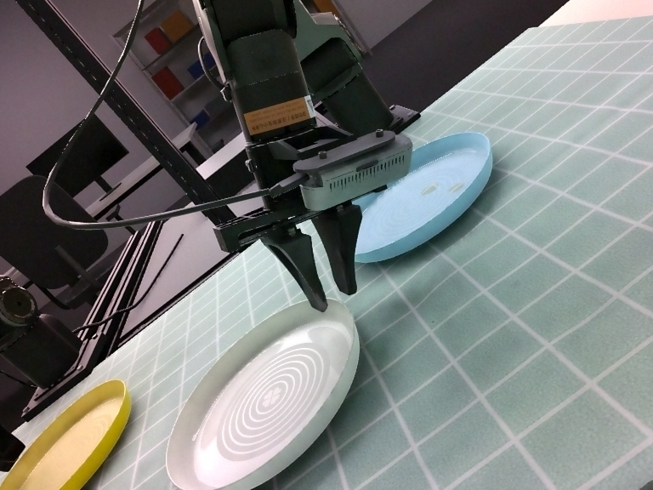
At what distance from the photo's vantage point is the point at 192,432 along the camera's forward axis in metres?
0.466

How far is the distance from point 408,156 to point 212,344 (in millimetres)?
340

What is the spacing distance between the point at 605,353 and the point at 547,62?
45.5 cm

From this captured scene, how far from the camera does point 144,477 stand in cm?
47.5

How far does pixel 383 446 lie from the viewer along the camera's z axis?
329 mm

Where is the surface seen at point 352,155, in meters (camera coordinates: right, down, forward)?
(0.016, -0.057, 0.353)

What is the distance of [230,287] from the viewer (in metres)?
0.715

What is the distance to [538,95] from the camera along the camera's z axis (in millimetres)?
580

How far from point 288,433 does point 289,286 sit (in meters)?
0.229

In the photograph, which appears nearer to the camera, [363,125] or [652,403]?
[652,403]

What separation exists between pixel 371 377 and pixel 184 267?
72.5cm

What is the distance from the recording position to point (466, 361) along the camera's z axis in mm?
339

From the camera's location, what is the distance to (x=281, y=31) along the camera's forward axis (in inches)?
15.11

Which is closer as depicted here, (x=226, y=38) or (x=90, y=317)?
(x=226, y=38)

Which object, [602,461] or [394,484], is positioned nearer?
[602,461]

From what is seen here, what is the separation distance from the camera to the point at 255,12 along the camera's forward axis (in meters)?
0.373

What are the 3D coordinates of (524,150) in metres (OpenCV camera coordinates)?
(0.180, -0.085, 0.504)
